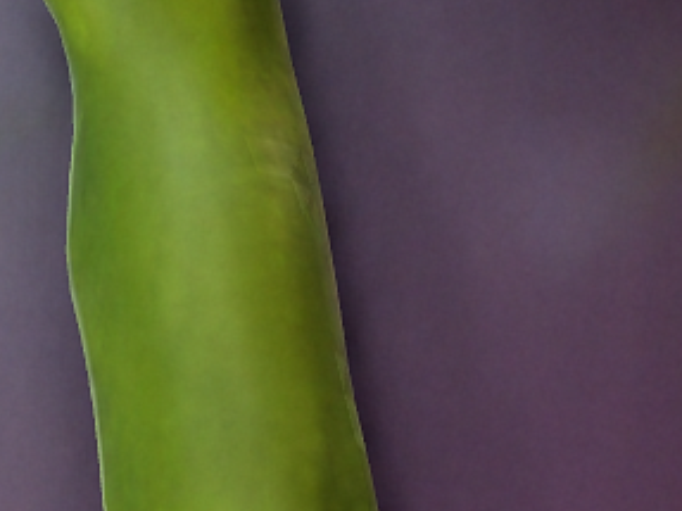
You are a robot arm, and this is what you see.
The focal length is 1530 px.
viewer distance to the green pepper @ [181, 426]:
0.144 meters
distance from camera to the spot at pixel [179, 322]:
0.146 meters
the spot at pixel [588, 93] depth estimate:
0.185 meters
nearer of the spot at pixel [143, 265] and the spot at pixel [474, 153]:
the spot at pixel [143, 265]
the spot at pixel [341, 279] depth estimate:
0.175 meters
